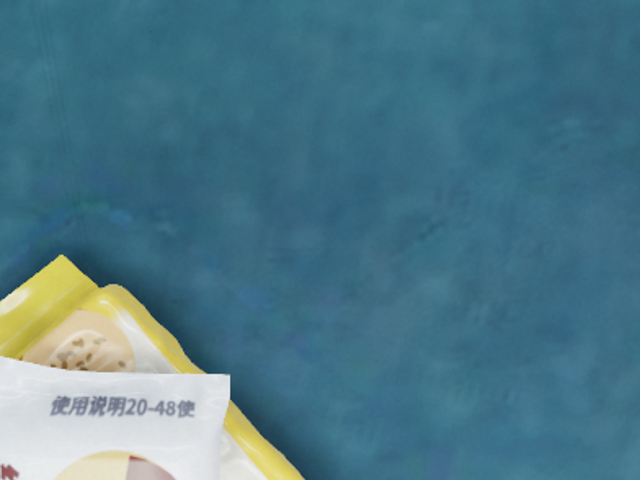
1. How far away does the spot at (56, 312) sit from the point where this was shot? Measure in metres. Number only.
0.27
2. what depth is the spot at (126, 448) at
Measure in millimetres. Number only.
235
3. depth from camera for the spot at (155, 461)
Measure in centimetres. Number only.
24
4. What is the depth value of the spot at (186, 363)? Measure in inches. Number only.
11
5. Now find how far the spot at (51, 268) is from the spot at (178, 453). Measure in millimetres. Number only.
85
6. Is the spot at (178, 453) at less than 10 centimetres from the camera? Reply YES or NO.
NO.
